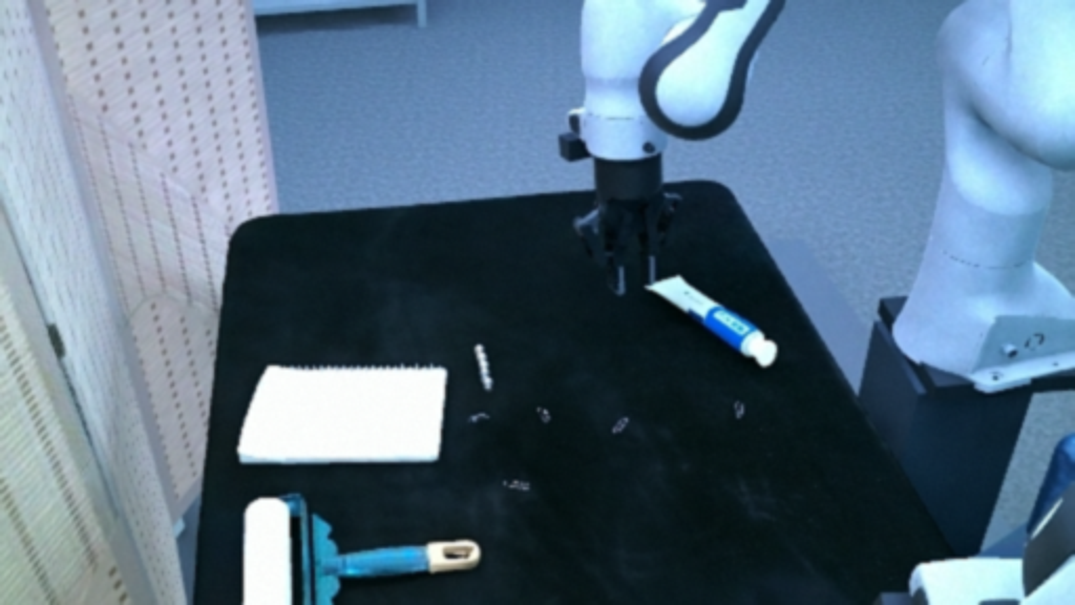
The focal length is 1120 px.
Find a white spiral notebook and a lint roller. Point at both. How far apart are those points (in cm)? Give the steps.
White spiral notebook: pixel (378, 421), depth ≈ 121.8 cm
Lint roller: pixel (267, 524), depth ≈ 105.0 cm
Gap in the image plane ≈ 11.3 cm
Depth gap = 121.8 − 105.0 = 16.8 cm
Total distance = √(gap in the image plane² + depth gap²) = √(11.3² + 16.8²) = 20.2 cm
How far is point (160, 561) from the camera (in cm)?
162.5
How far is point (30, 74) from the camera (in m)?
1.388
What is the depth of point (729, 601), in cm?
102.6
